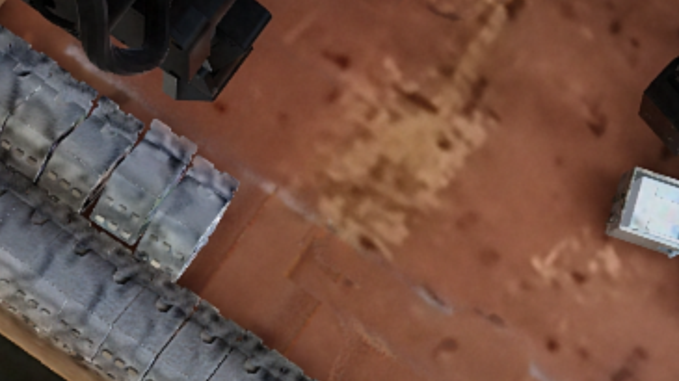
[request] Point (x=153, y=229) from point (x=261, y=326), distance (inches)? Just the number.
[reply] 2.9
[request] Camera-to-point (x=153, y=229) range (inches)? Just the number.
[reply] 24.8
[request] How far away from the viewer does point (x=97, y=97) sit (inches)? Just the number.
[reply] 26.6
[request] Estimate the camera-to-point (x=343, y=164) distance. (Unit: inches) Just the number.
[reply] 26.8
